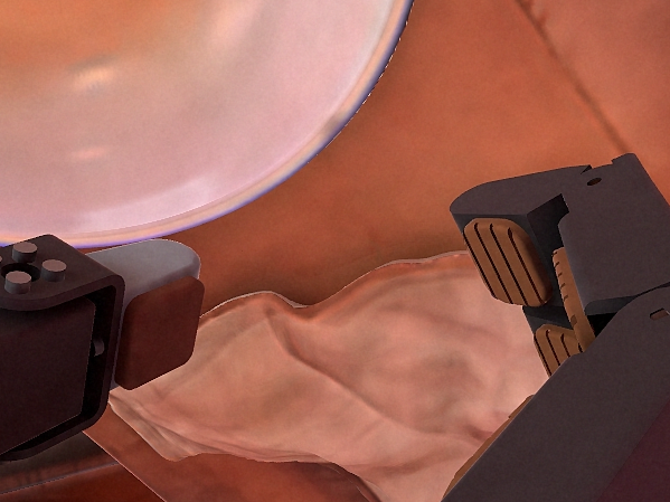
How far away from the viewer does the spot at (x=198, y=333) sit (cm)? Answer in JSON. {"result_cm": 33.4}
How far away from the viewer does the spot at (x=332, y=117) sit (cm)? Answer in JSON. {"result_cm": 23.8}
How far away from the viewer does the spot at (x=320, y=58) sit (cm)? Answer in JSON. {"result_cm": 23.6}
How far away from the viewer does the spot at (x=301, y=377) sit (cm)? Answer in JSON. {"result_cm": 32.2}
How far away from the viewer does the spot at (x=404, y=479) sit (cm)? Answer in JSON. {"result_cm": 34.0}
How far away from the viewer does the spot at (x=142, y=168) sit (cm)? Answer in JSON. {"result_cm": 26.5}
